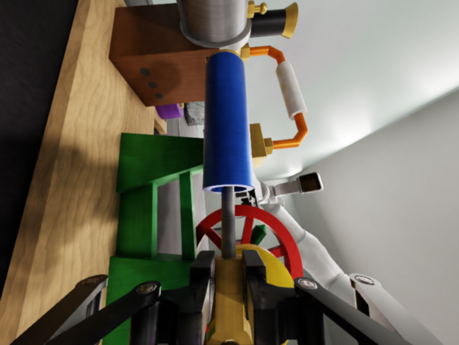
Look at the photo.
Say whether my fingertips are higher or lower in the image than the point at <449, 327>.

Higher

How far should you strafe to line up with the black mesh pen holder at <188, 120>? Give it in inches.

Left: 4.9 inches

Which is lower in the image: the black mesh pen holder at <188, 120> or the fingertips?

The fingertips

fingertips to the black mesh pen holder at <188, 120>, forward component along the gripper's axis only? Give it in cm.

33.6 centimetres

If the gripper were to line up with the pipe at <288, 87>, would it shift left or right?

Right

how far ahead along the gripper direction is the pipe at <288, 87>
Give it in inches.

2.0 inches

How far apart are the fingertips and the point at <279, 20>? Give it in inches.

9.7 inches

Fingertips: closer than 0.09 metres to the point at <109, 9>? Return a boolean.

False

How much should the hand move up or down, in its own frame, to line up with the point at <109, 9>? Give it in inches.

Up: 7.7 inches

